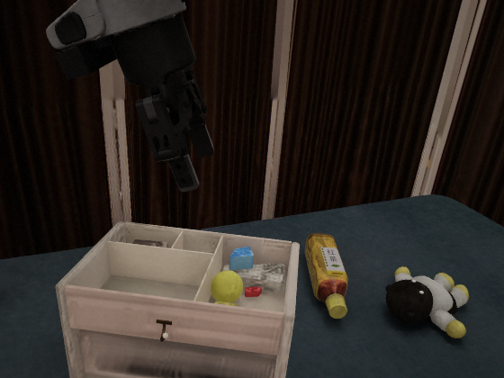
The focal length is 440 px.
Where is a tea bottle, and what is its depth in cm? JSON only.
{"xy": [321, 248], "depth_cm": 84.3}
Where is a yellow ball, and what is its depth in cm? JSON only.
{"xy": [225, 289], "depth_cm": 43.0}
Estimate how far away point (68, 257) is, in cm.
85.4
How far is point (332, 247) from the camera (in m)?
0.850
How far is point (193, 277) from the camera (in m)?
0.465
